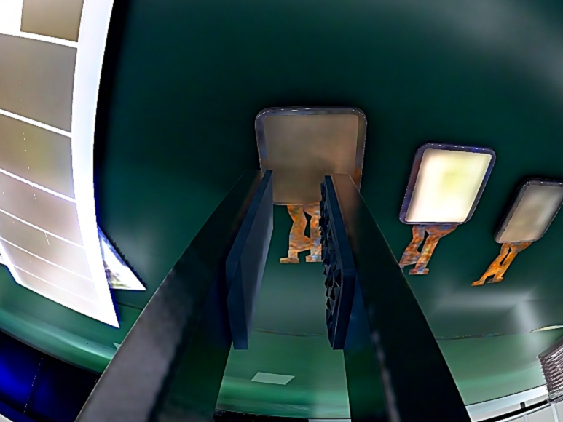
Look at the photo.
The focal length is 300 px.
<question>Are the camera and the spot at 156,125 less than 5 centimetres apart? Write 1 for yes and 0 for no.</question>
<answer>0</answer>
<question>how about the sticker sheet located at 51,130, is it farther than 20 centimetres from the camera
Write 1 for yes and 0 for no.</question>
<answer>0</answer>
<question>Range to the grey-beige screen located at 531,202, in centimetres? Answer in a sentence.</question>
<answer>Along the camera's viewing axis, the grey-beige screen located at 531,202 is 10.1 centimetres out.</answer>
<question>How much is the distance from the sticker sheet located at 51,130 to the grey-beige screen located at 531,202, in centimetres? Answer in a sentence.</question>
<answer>Measured point to point, the sticker sheet located at 51,130 and the grey-beige screen located at 531,202 are 20.0 centimetres apart.</answer>
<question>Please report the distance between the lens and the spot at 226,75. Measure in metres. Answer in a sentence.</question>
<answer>The camera sees the spot at 226,75 at a depth of 0.083 metres.</answer>
